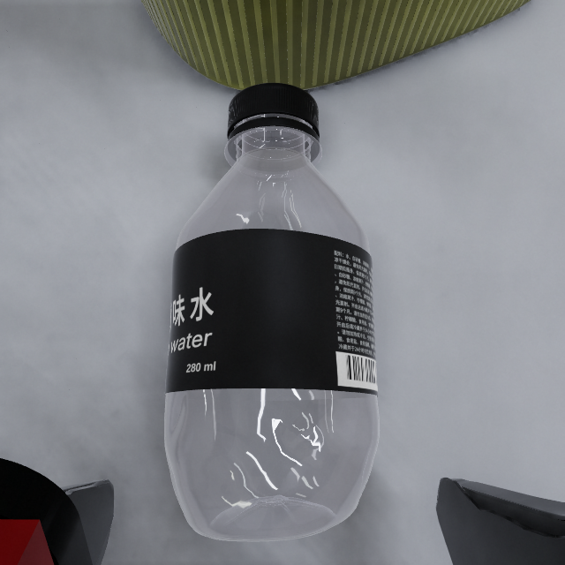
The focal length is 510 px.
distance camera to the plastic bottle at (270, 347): 12.7 cm
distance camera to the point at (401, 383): 18.6 cm
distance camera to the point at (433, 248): 19.9 cm
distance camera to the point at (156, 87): 21.9 cm
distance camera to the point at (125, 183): 20.8 cm
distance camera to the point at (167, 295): 19.5 cm
